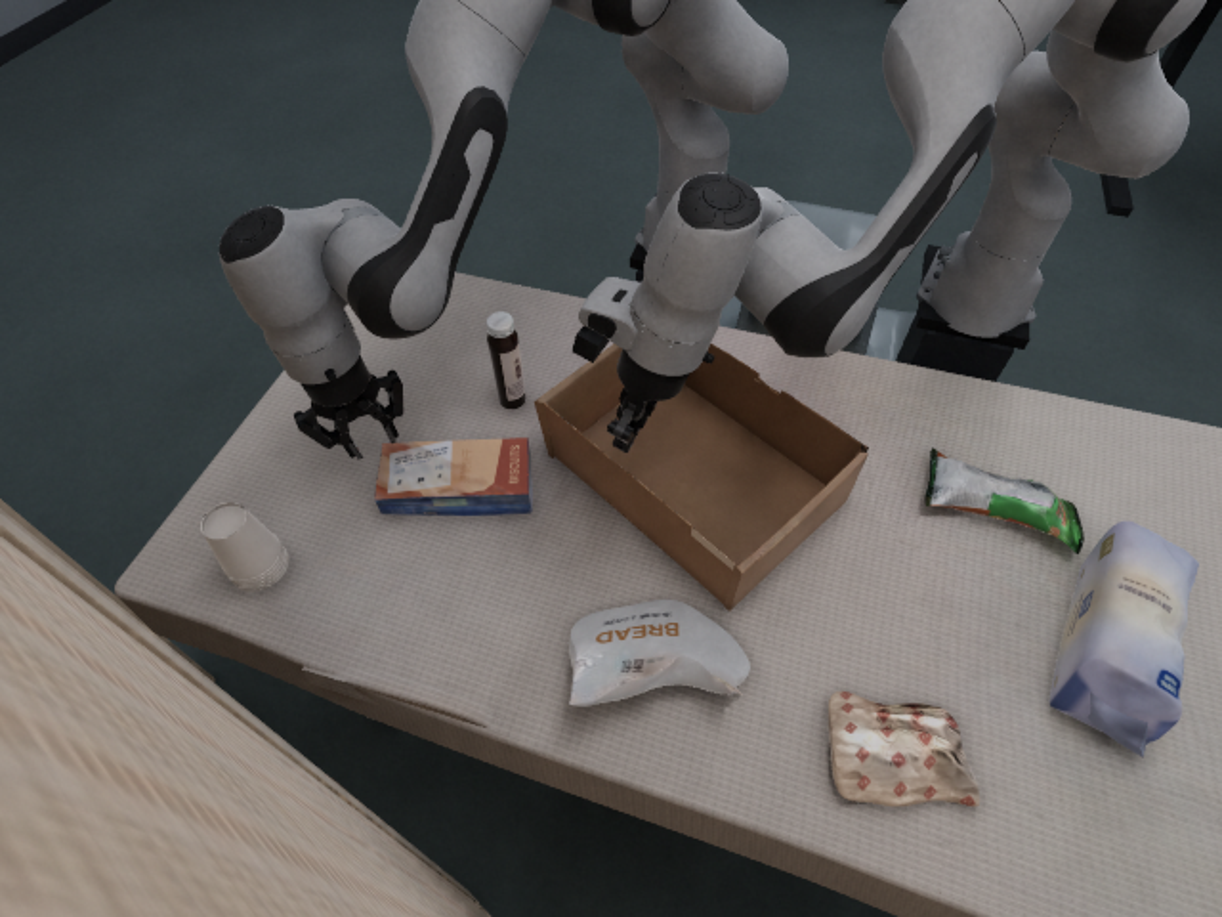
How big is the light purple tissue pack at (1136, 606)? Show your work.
Real size ≈ 24.0 cm
Edge pixels: (1108, 735), (1153, 533)
Size in pixels = √((1153 - 1108)² + (735 - 533)²) = 207 px
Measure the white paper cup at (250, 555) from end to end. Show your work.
Real size ≈ 12.4 cm
Edge pixels: (213, 508), (274, 584)
Size in pixels = √((274 - 213)² + (584 - 508)²) = 97 px
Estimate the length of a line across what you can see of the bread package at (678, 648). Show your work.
Real size ≈ 20.3 cm
Edge pixels: (571, 657), (738, 644)
Size in pixels = √((738 - 571)² + (657 - 644)²) = 168 px
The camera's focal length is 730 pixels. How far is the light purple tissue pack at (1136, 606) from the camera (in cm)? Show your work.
Depth = focal length · real size / size in pixels = 730 · 24.0 / 207 = 84.6 cm
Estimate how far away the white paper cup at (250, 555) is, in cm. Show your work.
Depth = focal length · real size / size in pixels = 730 · 12.4 / 97 = 93.3 cm
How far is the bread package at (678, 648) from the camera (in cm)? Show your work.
Depth = focal length · real size / size in pixels = 730 · 20.3 / 168 = 88.2 cm
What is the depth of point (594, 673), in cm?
79.1
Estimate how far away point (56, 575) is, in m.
0.325
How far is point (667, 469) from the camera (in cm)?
103.7
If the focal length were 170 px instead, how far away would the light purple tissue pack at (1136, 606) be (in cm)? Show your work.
Depth = focal length · real size / size in pixels = 170 · 24.0 / 207 = 19.7 cm
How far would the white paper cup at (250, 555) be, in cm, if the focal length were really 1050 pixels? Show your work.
Depth = focal length · real size / size in pixels = 1050 · 12.4 / 97 = 134.2 cm
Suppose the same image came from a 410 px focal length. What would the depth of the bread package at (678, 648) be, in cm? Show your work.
Depth = focal length · real size / size in pixels = 410 · 20.3 / 168 = 49.5 cm
